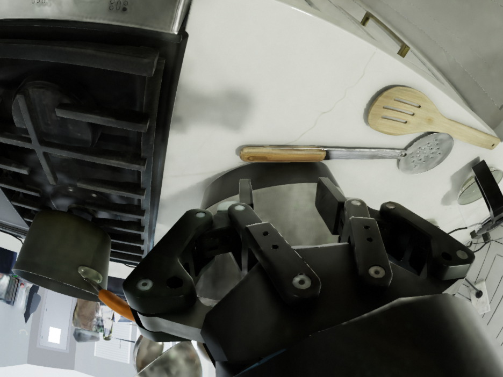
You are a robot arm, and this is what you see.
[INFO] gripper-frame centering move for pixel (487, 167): 38 cm to the right / 2 cm down
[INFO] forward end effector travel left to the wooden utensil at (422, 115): 9 cm
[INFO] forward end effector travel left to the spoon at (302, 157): 11 cm
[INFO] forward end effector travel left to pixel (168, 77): 6 cm
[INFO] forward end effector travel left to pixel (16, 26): 2 cm
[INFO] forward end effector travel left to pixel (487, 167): 10 cm
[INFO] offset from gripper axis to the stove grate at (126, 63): 11 cm to the left / 9 cm up
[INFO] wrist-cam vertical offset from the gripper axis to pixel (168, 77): 8 cm up
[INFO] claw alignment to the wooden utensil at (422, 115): 18 cm to the right / 5 cm up
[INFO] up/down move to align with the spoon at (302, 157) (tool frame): 1 cm down
